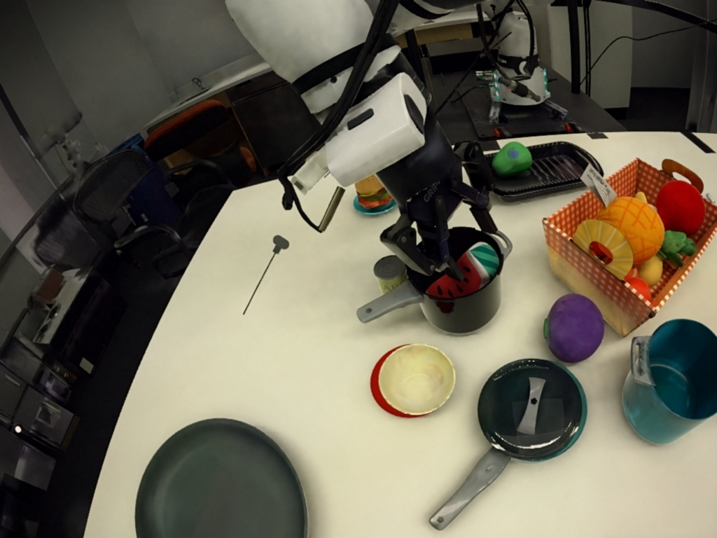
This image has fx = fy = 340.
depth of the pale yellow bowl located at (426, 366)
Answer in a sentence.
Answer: I'd estimate 37.8 centimetres.
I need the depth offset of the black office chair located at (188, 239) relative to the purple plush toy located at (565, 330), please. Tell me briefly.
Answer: 107.5 centimetres behind.
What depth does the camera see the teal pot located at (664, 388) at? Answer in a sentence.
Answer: The teal pot located at (664, 388) sits about 26.3 centimetres away.
